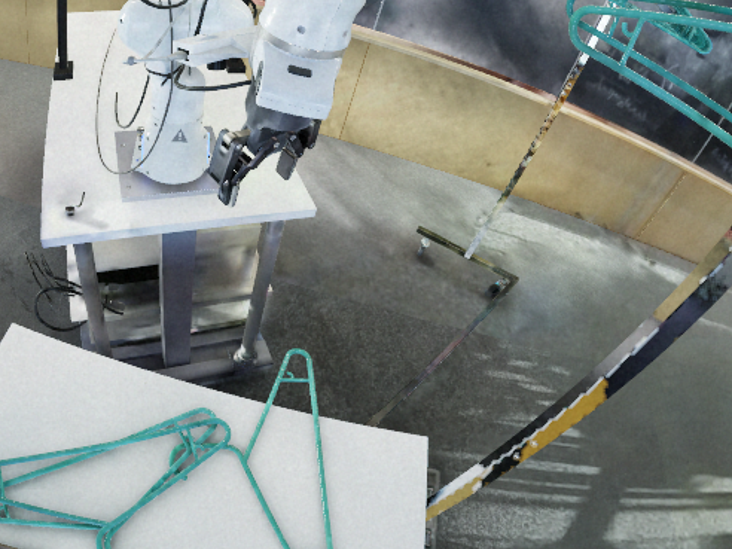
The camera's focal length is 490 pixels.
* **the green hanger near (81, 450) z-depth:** 58 cm.
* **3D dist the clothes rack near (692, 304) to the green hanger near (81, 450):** 74 cm.
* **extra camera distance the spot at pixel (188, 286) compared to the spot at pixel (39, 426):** 57 cm.
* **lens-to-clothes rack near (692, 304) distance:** 33 cm.
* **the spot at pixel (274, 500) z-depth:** 66 cm.
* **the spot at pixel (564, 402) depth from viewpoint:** 47 cm.
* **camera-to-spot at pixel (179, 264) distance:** 110 cm.
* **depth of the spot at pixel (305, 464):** 71 cm.
